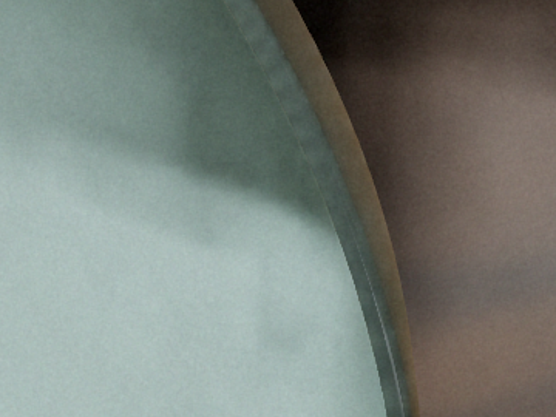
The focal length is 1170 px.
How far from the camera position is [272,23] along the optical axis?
91 millimetres

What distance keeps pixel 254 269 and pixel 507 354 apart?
0.05 m

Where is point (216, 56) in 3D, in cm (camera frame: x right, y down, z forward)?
(-0.6, -1.5, 11.5)

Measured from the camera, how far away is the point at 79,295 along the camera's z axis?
138 millimetres

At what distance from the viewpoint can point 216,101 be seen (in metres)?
0.12

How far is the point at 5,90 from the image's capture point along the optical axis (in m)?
0.13

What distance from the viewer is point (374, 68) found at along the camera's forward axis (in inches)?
5.64

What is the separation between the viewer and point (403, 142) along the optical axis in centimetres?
14.7

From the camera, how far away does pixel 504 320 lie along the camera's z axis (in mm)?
154

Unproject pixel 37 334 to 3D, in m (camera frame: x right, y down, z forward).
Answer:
(-0.029, 0.015, 0.144)

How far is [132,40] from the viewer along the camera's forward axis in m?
0.12

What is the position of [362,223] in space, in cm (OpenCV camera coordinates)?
(0.7, 0.1, 9.4)

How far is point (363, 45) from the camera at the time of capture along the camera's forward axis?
14.2cm
